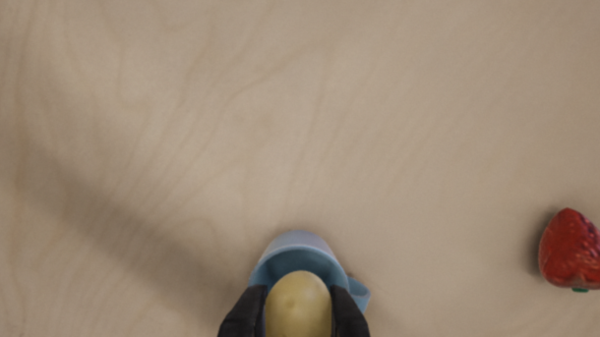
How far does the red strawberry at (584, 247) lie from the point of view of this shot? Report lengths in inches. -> About 8.1 inches.
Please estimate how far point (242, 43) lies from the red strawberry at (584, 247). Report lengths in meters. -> It comes to 0.227 meters.
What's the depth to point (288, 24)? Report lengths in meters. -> 0.215 meters, roughly.
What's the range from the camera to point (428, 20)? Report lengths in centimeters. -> I'd say 21.5 centimeters.
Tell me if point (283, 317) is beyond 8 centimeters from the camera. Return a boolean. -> true
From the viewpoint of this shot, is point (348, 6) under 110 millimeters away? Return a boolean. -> false
